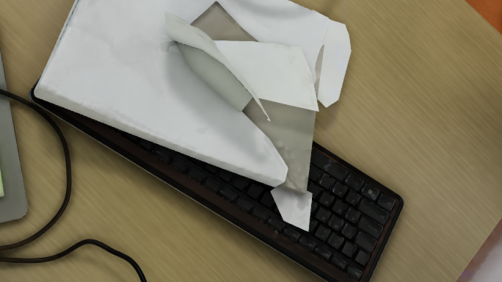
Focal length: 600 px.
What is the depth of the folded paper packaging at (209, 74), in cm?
68.3
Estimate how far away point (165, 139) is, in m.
0.655
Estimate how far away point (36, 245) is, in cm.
67.1
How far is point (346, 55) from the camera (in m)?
0.753
